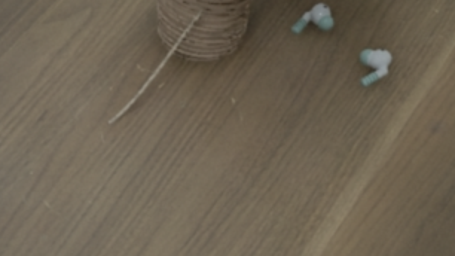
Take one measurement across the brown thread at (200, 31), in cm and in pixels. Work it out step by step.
Actual size: about 6.3 cm
Endpoints: (157, 18), (239, 44)
Size in pixels = sqrt((239 - 157)^2 + (44 - 18)^2) = 86 px
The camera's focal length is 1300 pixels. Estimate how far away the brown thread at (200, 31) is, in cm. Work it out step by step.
Depth = focal length * actual size / size in pixels = 1300 * 6.3 / 86 = 95.2 cm
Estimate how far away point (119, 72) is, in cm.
93.9
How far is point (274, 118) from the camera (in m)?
0.911
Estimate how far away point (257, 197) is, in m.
0.859
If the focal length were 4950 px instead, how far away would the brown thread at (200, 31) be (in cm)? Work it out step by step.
Depth = focal length * actual size / size in pixels = 4950 * 6.3 / 86 = 362.6 cm
